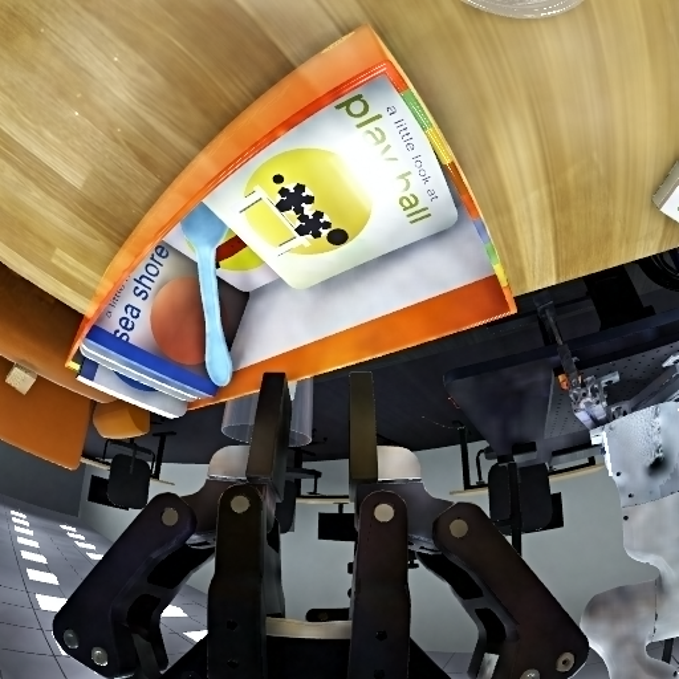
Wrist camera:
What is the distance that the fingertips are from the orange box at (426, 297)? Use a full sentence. Distance from the claw tips to the orange box at (426, 297) is estimated at 0.071 meters.
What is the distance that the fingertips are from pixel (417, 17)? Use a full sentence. Distance from the claw tips to pixel (417, 17) is estimated at 0.164 meters.
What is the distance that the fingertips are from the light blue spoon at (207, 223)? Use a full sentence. Distance from the claw tips to the light blue spoon at (207, 223) is estimated at 0.120 meters.
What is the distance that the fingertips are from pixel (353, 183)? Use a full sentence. Distance from the claw tips to pixel (353, 183) is estimated at 0.092 meters.
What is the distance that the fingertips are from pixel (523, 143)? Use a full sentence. Distance from the claw tips to pixel (523, 143) is estimated at 0.169 meters.
